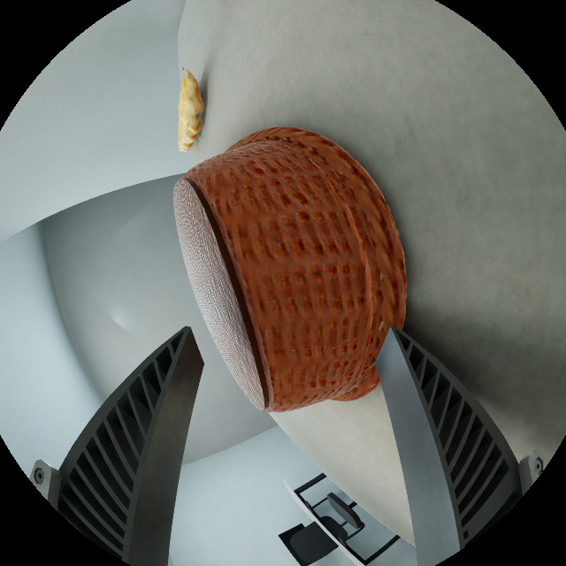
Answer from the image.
<question>What's the distance from my viewpoint to the bread seen at (193, 109)? Reply in plain English.</question>
<answer>Roughly 0.229 meters from the viewpoint.</answer>
<question>Judging from the image, how far is the bread seen at (193, 109) from the brown wicker basket seen at (316, 326)? Reply in plain English.</question>
<answer>About 0.334 meters, straight-line.</answer>
<question>Okay, the surface at (124, 182) versus the brown wicker basket seen at (316, 326): which one's closer to the camera? Reply in plain English.</question>
<answer>Looks like the brown wicker basket seen at (316, 326).</answer>
<question>Please report the distance between the lens and the surface at (287, 183). Reply in plain English.</question>
<answer>It's roughly 0.088 meters from the lens.</answer>
